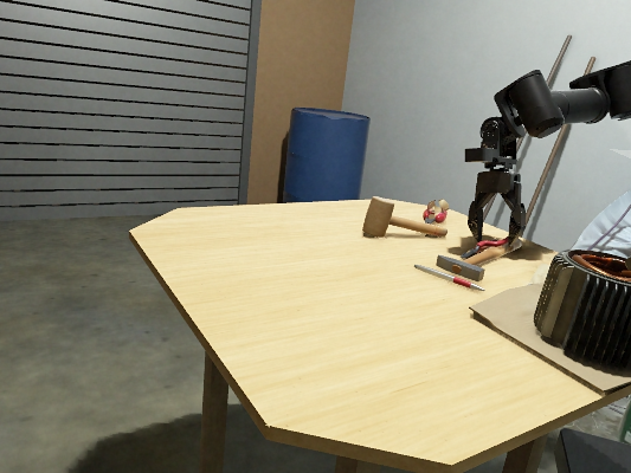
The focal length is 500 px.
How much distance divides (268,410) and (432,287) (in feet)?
1.52

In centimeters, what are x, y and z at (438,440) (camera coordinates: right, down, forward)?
(13.0, 21.5, 52.4)

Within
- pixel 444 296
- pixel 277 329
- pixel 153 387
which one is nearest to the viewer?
pixel 277 329

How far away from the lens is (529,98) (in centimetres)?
103.1

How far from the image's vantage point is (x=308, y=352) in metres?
0.66

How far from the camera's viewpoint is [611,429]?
6.016 ft

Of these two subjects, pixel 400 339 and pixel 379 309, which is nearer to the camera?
pixel 400 339

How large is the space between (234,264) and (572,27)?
242.7 centimetres

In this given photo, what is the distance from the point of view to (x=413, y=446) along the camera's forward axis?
51.2 cm

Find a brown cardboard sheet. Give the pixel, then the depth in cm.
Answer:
[523,300], 85.7 cm

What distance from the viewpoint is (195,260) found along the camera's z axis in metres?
0.92

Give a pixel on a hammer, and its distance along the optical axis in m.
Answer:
(475, 274), 0.958 m

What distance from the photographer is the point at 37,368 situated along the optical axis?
182.6 centimetres

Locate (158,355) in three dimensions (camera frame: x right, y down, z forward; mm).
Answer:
(-614, 465, 1986)

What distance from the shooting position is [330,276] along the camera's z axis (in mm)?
915

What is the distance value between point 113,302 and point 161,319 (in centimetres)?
28.5

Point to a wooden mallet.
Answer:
(385, 218)

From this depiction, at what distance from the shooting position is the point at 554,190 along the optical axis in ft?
8.71

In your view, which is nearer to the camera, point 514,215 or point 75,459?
point 514,215

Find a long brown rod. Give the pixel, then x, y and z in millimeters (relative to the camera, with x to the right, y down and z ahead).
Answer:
[560,134], at (1225, -512, 2466)

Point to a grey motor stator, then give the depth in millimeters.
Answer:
[624, 332], 678 millimeters

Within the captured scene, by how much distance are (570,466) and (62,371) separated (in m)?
1.64
